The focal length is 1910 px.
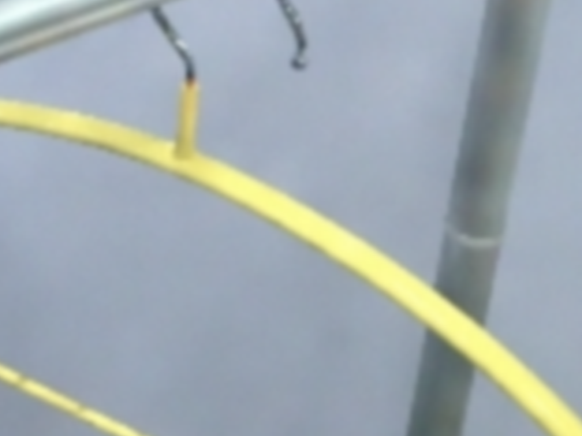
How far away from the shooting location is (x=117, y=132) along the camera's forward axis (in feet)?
1.92

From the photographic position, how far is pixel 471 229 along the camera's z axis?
726mm

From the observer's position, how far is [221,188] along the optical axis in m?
0.57

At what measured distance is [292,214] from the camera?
0.56 meters

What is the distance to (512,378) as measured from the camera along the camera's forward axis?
1.786ft

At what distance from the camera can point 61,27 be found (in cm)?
49.4
